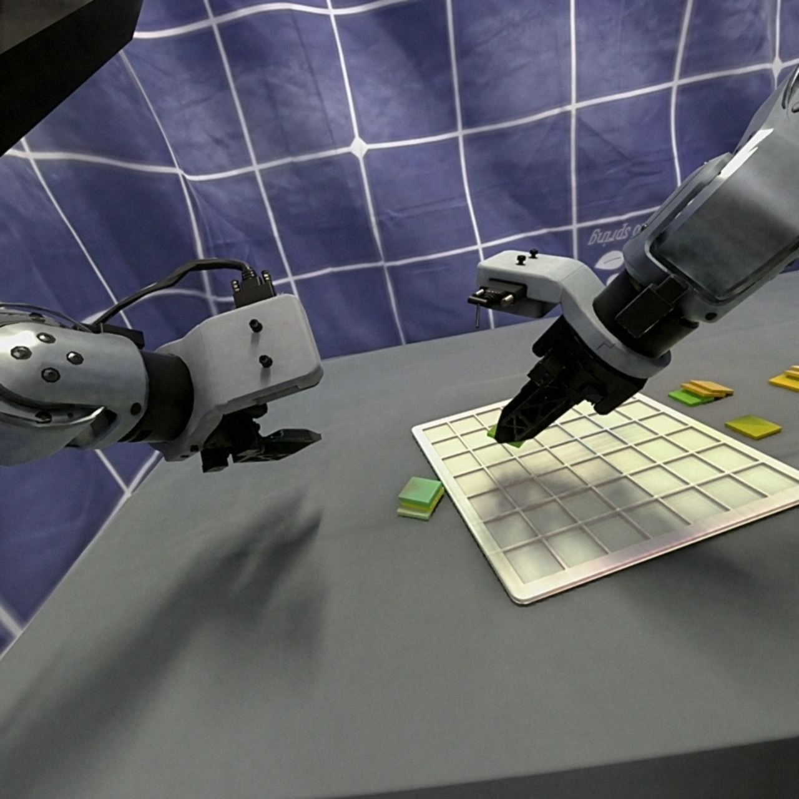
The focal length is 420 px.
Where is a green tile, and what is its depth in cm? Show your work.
Location: (417, 495)
Edge pixels: (404, 487), (436, 494)
Apparent size = sqrt((436 - 404)**2 + (494 - 487)**2) = 33 px
True size ~ 2.7 cm
Distance = focal length * true size / apparent size = 420 * 2.7 / 33 = 34.4 cm
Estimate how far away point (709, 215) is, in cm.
18.0
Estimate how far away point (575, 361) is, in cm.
24.2
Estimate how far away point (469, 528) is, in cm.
30.7
